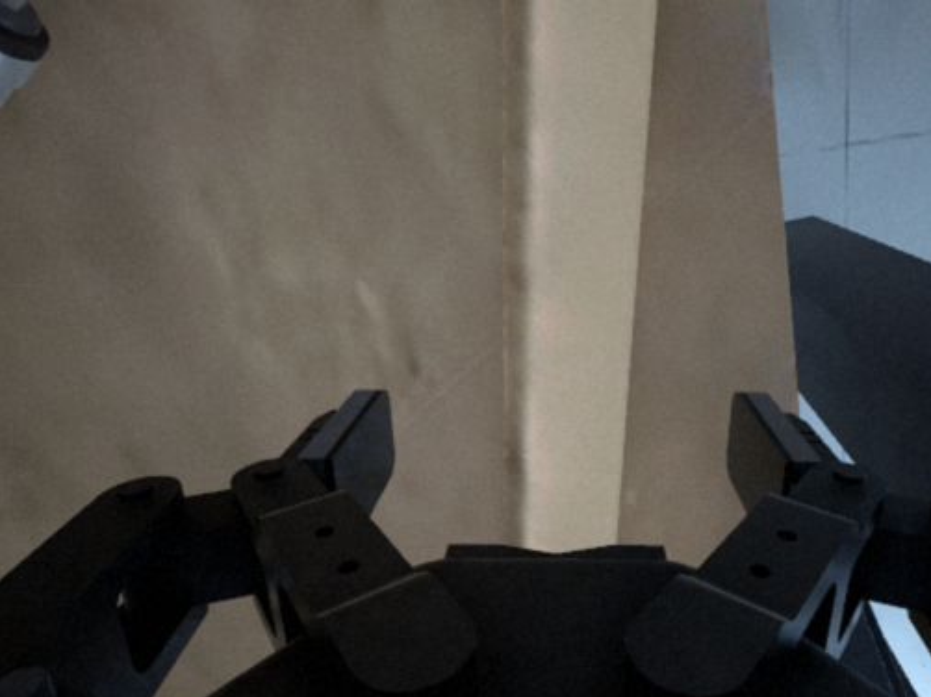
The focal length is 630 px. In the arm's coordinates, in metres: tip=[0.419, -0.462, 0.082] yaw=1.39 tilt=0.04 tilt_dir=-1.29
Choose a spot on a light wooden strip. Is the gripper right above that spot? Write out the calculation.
Light wooden strip: at (605, 45)
Going straight down, the gripper lands at: (574, 297)
Offset right in the picture ≈ 0.011 m
Offset up in the picture ≈ 0.096 m
Picture right, in the arm's axes = (cos(yaw), sin(yaw)) = (cos(1.39), sin(1.39)) = (0.180, 0.984)
Picture up, in the arm's axes = (-sin(yaw), cos(yaw)) = (-0.984, 0.180)
Move = offset right × picture right + offset up × picture up = 0.011 × (0.180, 0.984) + 0.096 × (-0.984, 0.180) = (-0.092, 0.028) m
Goal = tip + move = (0.419, -0.462) + (-0.092, 0.028) = (0.327, -0.434) m
Distance to move = √((-0.092)² + 0.028²) = 0.096 m
Lined up (within 0.02 m)? 0.096 ≥ 0.02, so no
